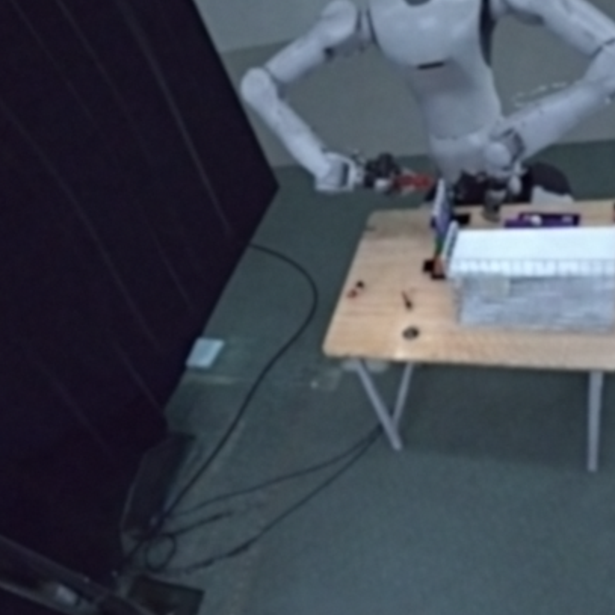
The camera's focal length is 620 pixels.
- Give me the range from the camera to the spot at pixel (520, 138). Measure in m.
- Around 1.64 metres
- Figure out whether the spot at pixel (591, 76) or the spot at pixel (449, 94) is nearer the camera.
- The spot at pixel (591, 76)
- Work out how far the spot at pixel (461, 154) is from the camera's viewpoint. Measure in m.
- Around 1.88 metres
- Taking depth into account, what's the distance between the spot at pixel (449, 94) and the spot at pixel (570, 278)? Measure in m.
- Around 0.63 metres
